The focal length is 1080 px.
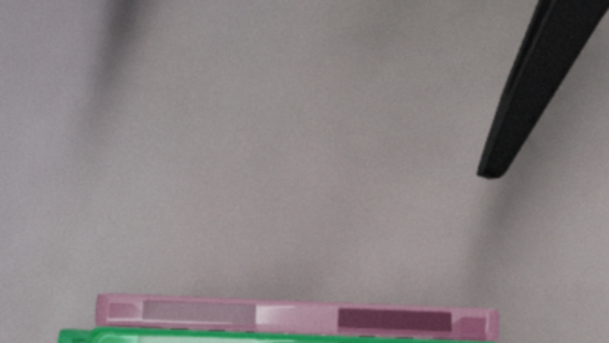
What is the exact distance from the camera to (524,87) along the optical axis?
180mm

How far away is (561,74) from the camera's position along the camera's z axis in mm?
178

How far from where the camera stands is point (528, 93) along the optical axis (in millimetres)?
180

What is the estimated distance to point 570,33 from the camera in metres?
0.176

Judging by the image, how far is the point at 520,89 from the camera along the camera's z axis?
0.180 m

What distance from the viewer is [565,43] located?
0.578 feet
